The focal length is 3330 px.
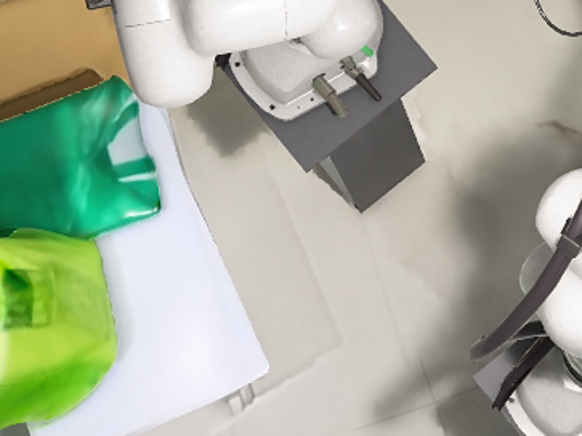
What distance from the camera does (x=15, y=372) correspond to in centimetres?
507.6

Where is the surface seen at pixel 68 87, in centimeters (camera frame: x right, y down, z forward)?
(-36.6, -21.5, 547.9)

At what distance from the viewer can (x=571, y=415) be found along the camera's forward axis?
14.621ft

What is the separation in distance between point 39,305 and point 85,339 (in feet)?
0.379

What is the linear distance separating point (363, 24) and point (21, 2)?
52.69 inches

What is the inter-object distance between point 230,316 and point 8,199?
0.394 m

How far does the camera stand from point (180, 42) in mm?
4032

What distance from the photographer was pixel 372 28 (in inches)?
169.56

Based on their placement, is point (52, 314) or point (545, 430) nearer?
point (545, 430)

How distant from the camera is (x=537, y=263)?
4.191m

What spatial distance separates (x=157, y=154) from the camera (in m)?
5.244

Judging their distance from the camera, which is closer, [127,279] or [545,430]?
[545,430]

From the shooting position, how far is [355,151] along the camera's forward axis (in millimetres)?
4988

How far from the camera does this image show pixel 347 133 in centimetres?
464.0

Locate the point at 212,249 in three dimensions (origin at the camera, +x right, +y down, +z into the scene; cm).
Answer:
(-12.3, 4.9, 521.6)

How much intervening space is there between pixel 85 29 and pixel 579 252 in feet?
5.930

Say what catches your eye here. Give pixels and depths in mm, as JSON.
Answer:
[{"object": "lime green bag", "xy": [5, 358], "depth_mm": 5051}]

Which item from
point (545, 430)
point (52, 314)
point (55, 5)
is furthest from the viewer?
point (55, 5)
